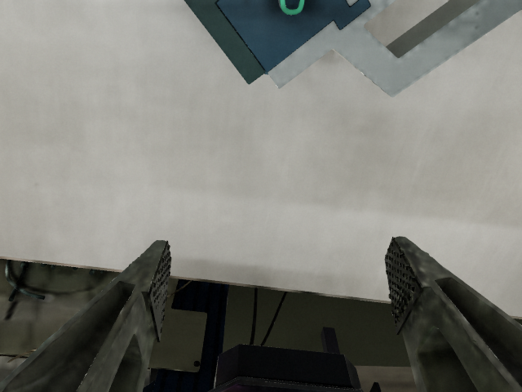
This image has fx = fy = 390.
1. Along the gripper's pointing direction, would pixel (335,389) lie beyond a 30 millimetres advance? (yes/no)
No.
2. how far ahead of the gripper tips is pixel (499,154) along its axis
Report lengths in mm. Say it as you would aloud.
One hundred sixty-one millimetres.
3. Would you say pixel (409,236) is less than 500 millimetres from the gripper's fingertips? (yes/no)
Yes.
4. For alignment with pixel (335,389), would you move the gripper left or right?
Right.
